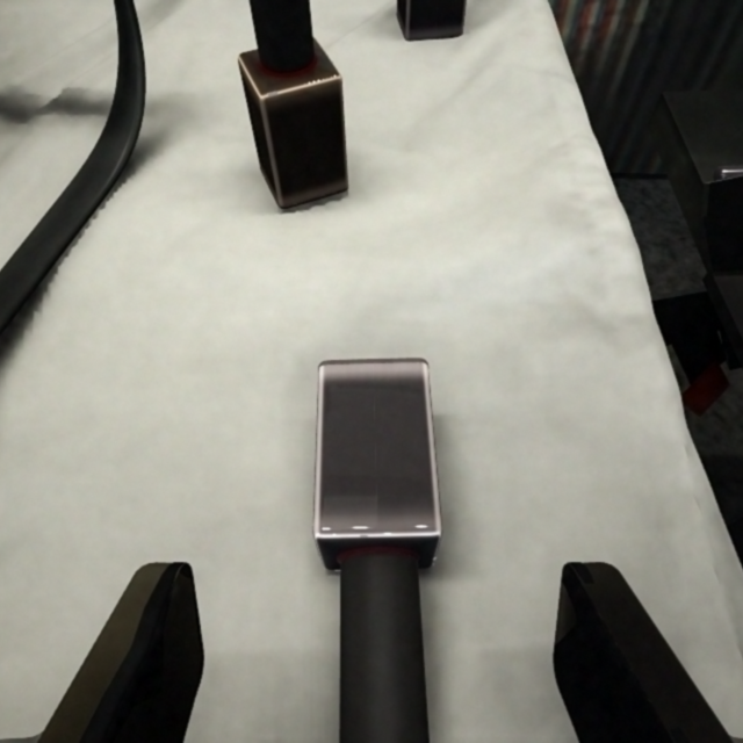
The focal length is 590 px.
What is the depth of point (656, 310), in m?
0.31
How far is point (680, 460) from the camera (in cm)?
14.3
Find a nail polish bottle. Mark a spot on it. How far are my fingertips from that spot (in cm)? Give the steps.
Where the fingertips would meet: pixel (376, 596), depth ~ 9.2 cm
Nail polish bottle: pixel (380, 509), depth ~ 12.0 cm
Forward = object depth - fingertip depth = 12.0 - 9.2 = 2.8 cm
Right of the fingertips ~ 0.2 cm
Down from the fingertips ~ -0.7 cm
Total distance = sqrt(forward**2 + right**2 + down**2) = sqrt(2.8**2 + 0.2**2 + (-0.7)**2) = 2.9 cm
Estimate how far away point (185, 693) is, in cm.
8.2
